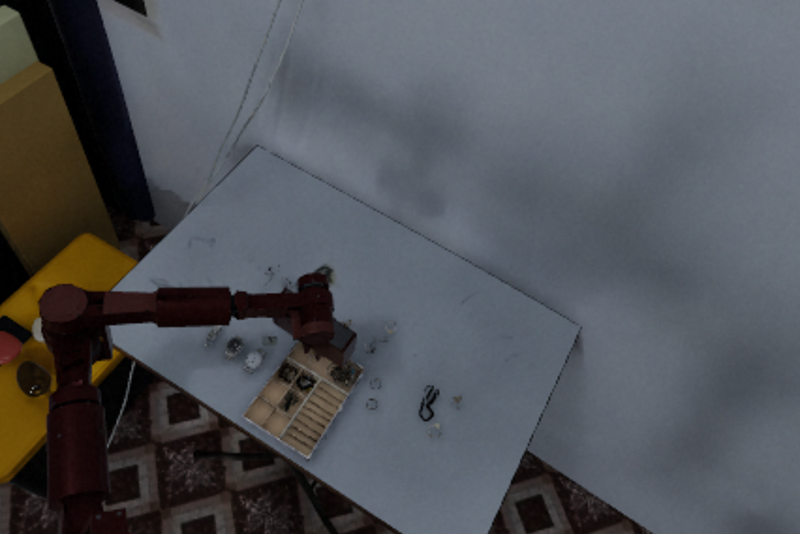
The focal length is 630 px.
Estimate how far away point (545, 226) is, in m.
1.313
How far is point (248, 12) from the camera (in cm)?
133.1
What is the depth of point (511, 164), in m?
1.244
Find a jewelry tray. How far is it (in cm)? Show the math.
Position in the image: (261, 418)
Opposite edges: (272, 374), (337, 416)
Size in pixels = √((337 − 272)² + (416 − 374)²) = 77 px
Actual size ≈ 16.1 cm
Depth = focal length × actual size ÷ size in pixels = 630 × 16.1 ÷ 77 = 131.7 cm
